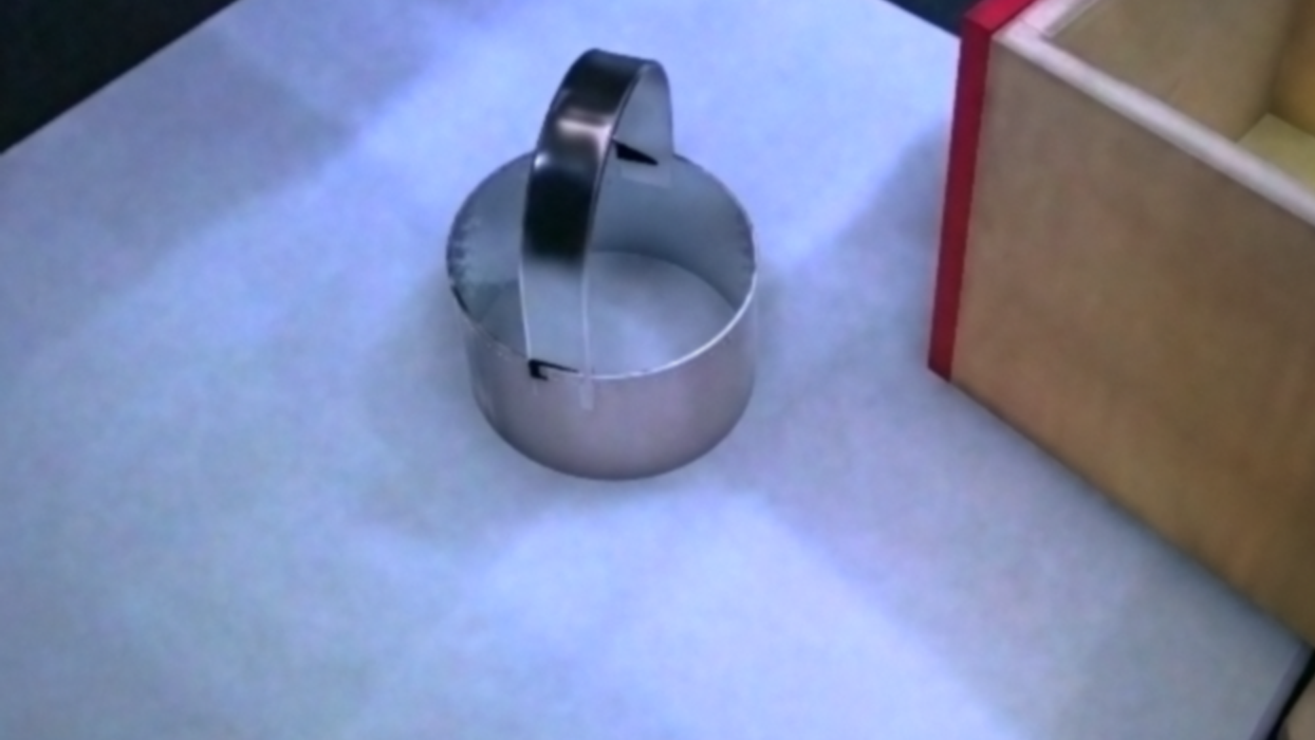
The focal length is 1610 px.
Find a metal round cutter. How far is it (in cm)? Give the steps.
Location: (502, 231)
Opposite edges: (454, 297), (756, 235)
Size in the image = √((756 − 454)² + (297 − 235)²) = 308 px
Real size ≈ 5.9 cm
Depth = focal length × real size ÷ size in the image = 1610 × 5.9 ÷ 308 = 30.8 cm
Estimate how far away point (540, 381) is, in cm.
27.9
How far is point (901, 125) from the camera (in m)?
0.365
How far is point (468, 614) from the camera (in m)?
0.279
